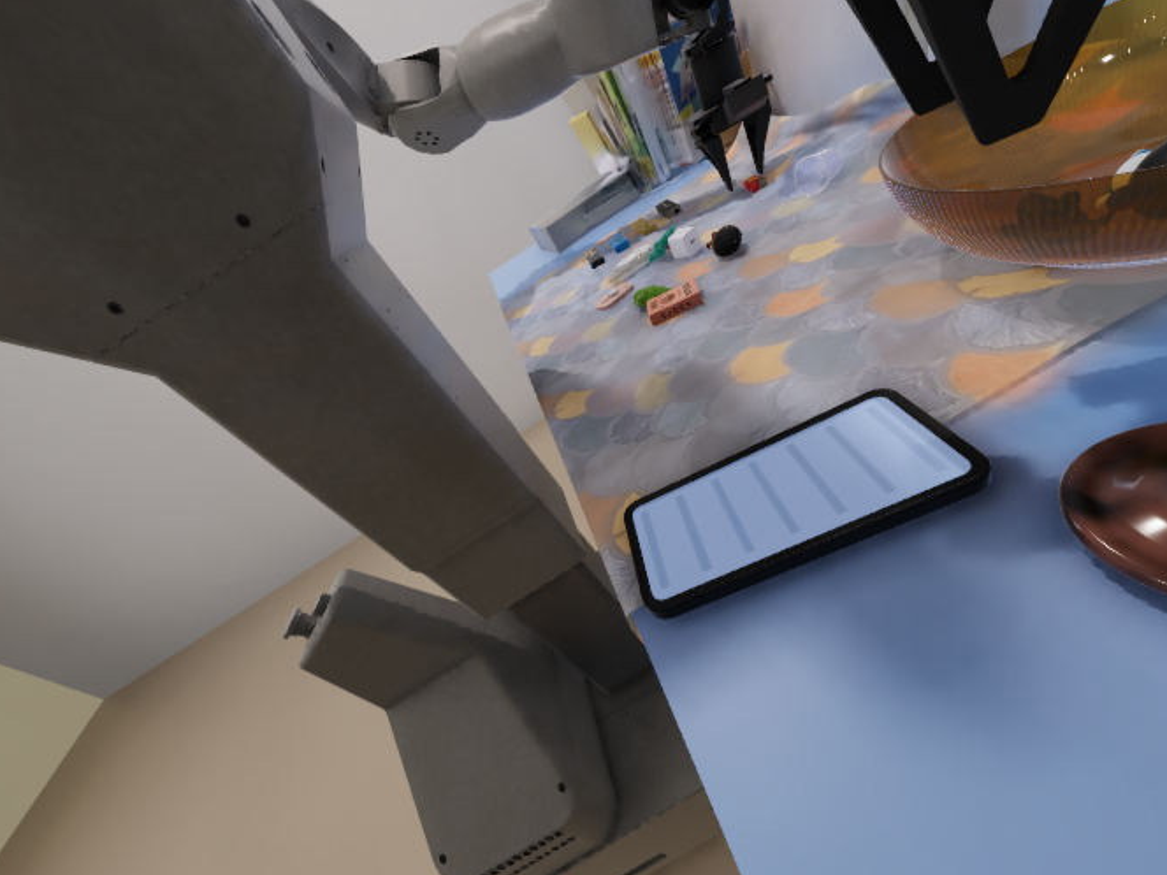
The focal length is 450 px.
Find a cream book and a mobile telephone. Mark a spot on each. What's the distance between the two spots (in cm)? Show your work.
Cream book: at (610, 143), depth ≈ 91.2 cm
Mobile telephone: at (698, 519), depth ≈ 24.2 cm
Offset across the image ≈ 69.8 cm
Depth offset = 91.2 - 24.2 = 67.0 cm
Straight-line distance = sqrt(offset across the image^2 + depth offset^2) = sqrt(69.8^2 + 67.0^2) = 96.8 cm
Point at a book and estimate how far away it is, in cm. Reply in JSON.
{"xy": [672, 125], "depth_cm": 85.3}
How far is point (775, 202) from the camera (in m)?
0.549
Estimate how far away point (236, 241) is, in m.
0.298
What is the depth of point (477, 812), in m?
0.578
